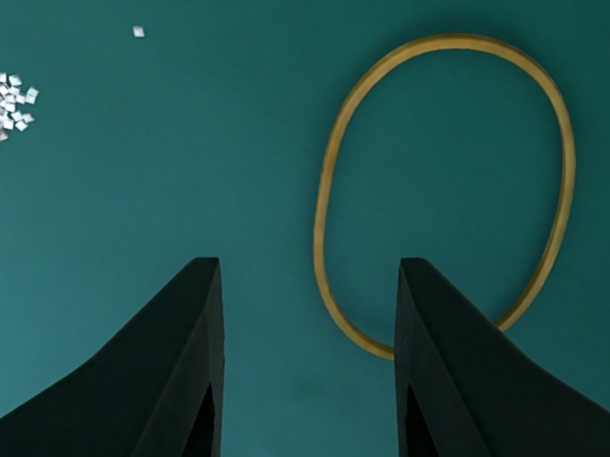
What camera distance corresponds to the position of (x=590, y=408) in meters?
0.075

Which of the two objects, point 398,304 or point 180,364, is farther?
point 398,304

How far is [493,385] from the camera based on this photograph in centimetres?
7.9

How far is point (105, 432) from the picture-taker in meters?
0.071

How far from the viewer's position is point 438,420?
8.8cm

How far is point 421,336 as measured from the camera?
9.6 cm

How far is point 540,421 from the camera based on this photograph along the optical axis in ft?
0.238

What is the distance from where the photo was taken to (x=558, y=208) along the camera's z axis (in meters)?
0.139

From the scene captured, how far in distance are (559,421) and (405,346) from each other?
37mm

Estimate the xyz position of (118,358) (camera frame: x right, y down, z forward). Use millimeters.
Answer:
(-15, 11, 84)

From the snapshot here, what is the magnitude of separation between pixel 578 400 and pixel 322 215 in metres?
0.066

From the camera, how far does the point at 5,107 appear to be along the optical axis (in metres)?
0.132

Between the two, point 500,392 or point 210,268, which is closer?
point 500,392

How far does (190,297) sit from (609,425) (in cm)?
4.3

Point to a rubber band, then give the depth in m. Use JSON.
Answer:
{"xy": [494, 47], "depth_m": 0.124}

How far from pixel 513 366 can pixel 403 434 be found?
31 millimetres

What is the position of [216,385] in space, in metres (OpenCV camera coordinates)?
(-0.009, 0.017, 0.111)
